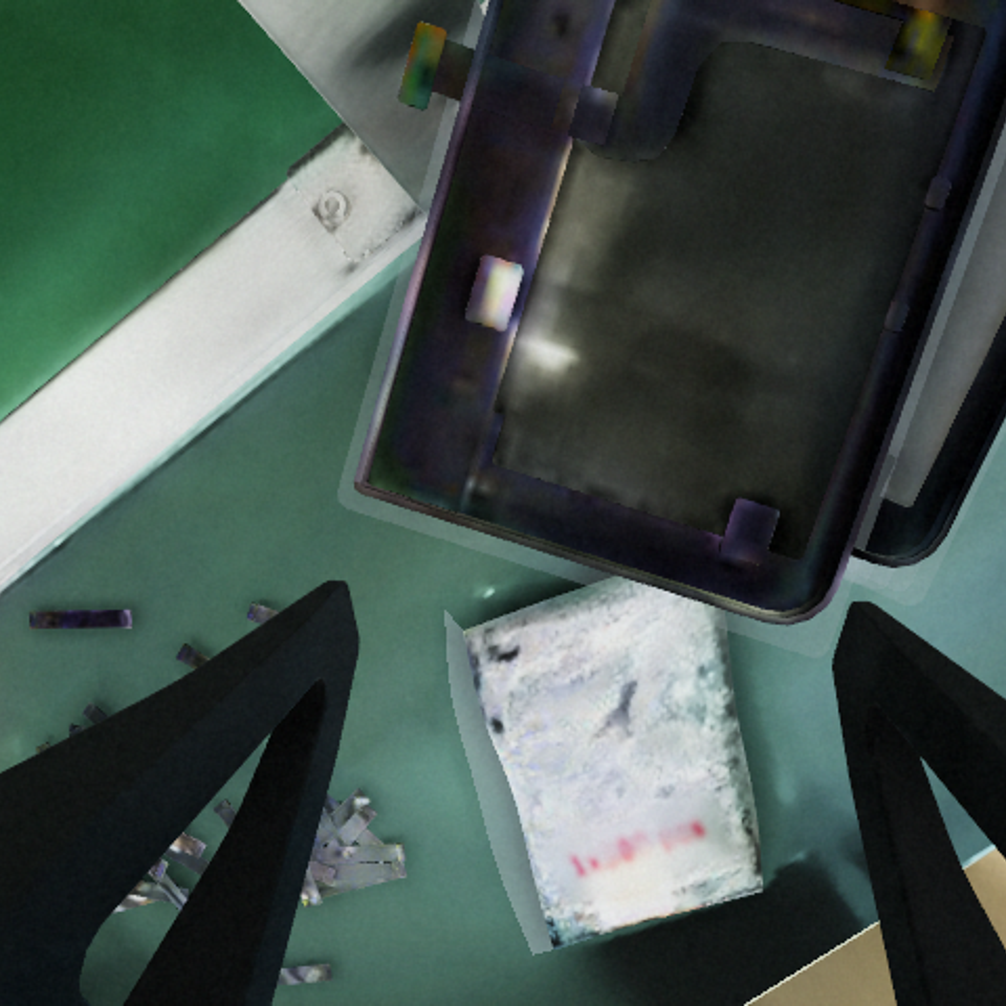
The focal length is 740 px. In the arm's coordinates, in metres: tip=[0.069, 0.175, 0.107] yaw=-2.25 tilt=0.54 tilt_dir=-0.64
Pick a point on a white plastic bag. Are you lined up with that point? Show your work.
White plastic bag: at (625, 826)
Where the gripper would land: (597, 583)
Offset right in the image ≈ 0.013 m
Offset up in the image ≈ -0.118 m
Image right, in the arm's axes = (cos(yaw), sin(yaw)) = (cos(-2.25), sin(-2.25)) = (-0.628, -0.778)
Image up, in the arm's axes = (-sin(yaw), cos(yaw)) = (0.778, -0.628)
Move = offset right × image right + offset up × image up = 0.013 × (-0.628, -0.778) + (-0.118) × (0.778, -0.628) = (-0.100, 0.064) m
Goal = tip + move = (0.069, 0.175) + (-0.100, 0.064) = (-0.031, 0.239) m
Distance to move = √((-0.100)² + 0.064²) = 0.119 m
Lined up (within 0.02 m)? 0.119 ≥ 0.02, so no
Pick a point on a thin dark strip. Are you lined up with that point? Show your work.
Thin dark strip: at (66, 619)
Where the gripper would land: (597, 583)
Offset right in the image ≈ -0.217 m
Offset up in the image ≈ -0.052 m
Image right, in the arm's axes = (cos(yaw), sin(yaw)) = (cos(-2.25), sin(-2.25)) = (-0.628, -0.778)
Image up, in the arm's axes = (-sin(yaw), cos(yaw)) = (0.778, -0.628)
Move = offset right × image right + offset up × image up = -0.217 × (-0.628, -0.778) + (-0.052) × (0.778, -0.628) = (0.096, 0.201) m
Goal = tip + move = (0.069, 0.175) + (0.096, 0.201) = (0.165, 0.376) m
Distance to move = √(0.096² + 0.201²) = 0.223 m
Lined up (within 0.02 m)? 0.223 ≥ 0.02, so no
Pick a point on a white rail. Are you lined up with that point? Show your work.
White rail: at (166, 336)
Where the gripper would land: (597, 583)
Offset right in the image ≈ -0.175 m
Offset up in the image ≈ 0.063 m
Image right, in the arm's axes = (cos(yaw), sin(yaw)) = (cos(-2.25), sin(-2.25)) = (-0.628, -0.778)
Image up, in the arm's axes = (-sin(yaw), cos(yaw)) = (0.778, -0.628)
Move = offset right × image right + offset up × image up = -0.175 × (-0.628, -0.778) + 0.063 × (0.778, -0.628) = (0.159, 0.097) m
Goal = tip + move = (0.069, 0.175) + (0.159, 0.097) = (0.228, 0.272) m
Distance to move = √(0.159² + 0.097²) = 0.186 m
Lined up (within 0.02 m)? 0.186 ≥ 0.02, so no
